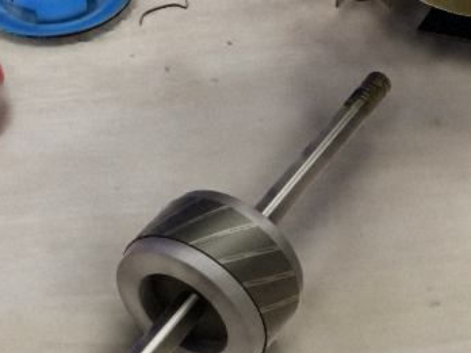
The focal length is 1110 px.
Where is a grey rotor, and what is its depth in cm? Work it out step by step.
Position in the image: (200, 264)
Endpoints: (199, 189), (303, 285)
Size in the image = √((303 - 199)² + (285 - 189)²) = 142 px
True size ≈ 3.7 cm
Distance = focal length · true size / size in the image = 1110 · 3.7 / 142 = 28.9 cm
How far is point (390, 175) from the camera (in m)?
0.347
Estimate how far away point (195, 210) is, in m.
0.279
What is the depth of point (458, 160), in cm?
35.0
